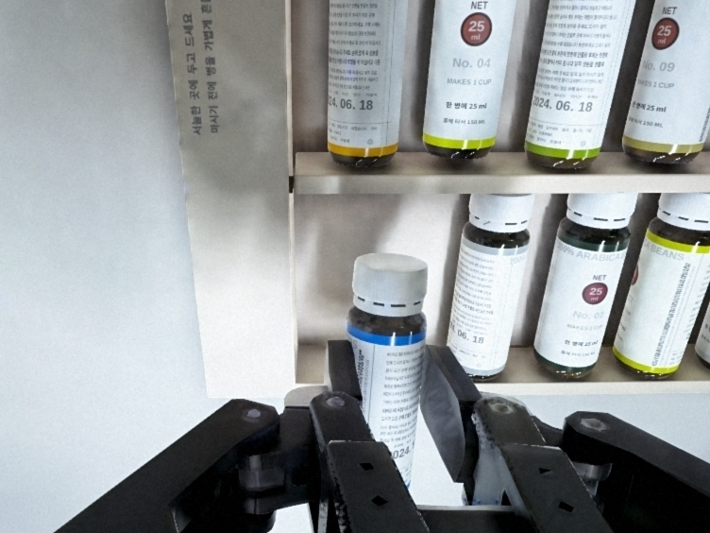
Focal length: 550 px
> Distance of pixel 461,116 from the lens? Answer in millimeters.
180 mm.
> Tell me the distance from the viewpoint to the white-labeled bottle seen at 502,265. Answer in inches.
8.0 in.
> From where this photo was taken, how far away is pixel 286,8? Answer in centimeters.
16.6 cm.
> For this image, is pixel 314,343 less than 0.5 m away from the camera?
Yes.
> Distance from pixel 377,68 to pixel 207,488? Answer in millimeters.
129 mm.
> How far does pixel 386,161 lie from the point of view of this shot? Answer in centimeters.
18.8 cm.
